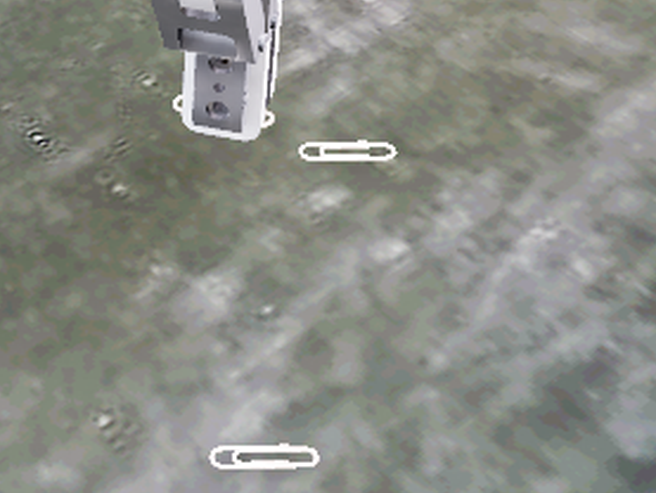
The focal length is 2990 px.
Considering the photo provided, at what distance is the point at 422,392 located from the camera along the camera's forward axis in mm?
810

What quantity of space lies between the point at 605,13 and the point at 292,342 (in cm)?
18.6

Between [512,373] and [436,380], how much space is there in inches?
0.85

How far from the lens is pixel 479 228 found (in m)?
0.86

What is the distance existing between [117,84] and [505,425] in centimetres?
17.3

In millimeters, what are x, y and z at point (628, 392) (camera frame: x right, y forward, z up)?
(82, 817, -40)

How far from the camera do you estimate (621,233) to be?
86.5 cm

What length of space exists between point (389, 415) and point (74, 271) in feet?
0.33

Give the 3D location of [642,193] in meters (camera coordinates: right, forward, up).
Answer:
(0.093, 0.879, 0.016)

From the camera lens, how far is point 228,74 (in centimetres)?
80.0

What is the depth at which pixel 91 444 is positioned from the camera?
78.4cm

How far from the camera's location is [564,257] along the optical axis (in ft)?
2.81

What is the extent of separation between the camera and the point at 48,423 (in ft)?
2.59

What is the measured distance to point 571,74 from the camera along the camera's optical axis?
918 millimetres

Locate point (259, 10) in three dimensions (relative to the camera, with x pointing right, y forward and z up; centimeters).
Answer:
(-1.7, 76.1, 6.0)

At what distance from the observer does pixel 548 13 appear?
940 mm

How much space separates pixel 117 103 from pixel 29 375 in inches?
4.64

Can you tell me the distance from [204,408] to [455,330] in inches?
3.06
